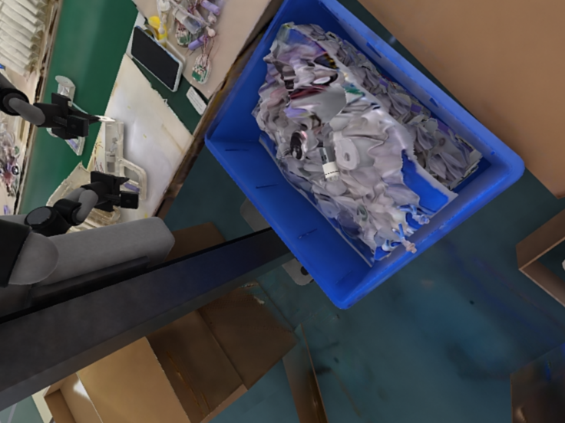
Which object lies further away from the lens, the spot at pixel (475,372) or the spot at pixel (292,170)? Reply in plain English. It's the spot at pixel (475,372).
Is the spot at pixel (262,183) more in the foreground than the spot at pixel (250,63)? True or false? false
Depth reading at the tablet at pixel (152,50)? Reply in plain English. 76.4 centimeters, roughly.
